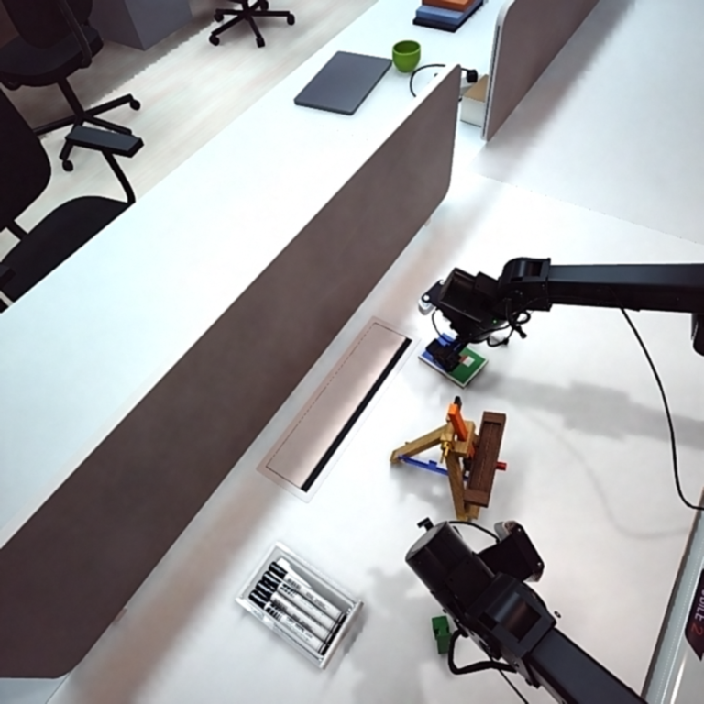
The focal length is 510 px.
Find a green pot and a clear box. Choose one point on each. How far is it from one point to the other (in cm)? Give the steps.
Green pot: pixel (401, 57), depth ≈ 154.0 cm
Clear box: pixel (312, 575), depth ≈ 79.1 cm
Gap in the image plane ≈ 125.3 cm
Depth gap = 154.0 - 79.1 = 74.9 cm
Distance = √(gap in the image plane² + depth gap²) = √(125.3² + 74.9²) = 146.0 cm
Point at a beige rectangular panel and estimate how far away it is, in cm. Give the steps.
Position in the image: (337, 400)
Edge pixels: (283, 477), (392, 331)
Size in pixels = √((392 - 283)² + (477 - 331)²) = 182 px
Real size ≈ 36.6 cm
Distance = focal length × real size / size in pixels = 510 × 36.6 / 182 = 102.6 cm
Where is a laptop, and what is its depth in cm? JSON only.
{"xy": [341, 82], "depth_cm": 156.7}
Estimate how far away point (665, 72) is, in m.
1.475
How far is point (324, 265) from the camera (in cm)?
86.0
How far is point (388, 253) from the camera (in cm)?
107.8
